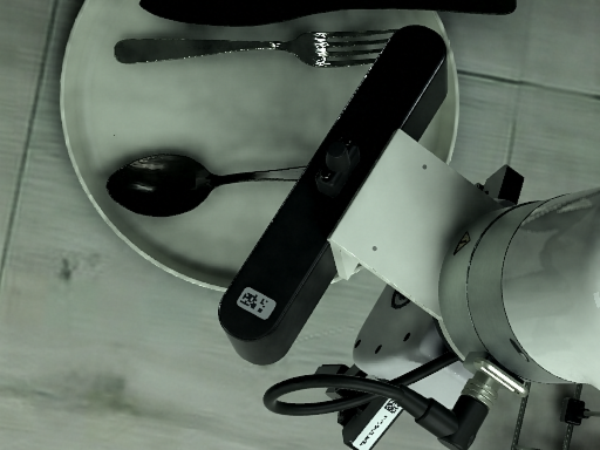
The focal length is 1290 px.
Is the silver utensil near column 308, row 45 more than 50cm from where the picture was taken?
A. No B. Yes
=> B. Yes
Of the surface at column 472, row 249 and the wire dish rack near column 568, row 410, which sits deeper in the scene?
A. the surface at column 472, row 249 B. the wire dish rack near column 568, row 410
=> B. the wire dish rack near column 568, row 410
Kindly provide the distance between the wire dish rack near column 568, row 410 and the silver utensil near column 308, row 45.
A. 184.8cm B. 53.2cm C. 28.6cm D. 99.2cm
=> C. 28.6cm
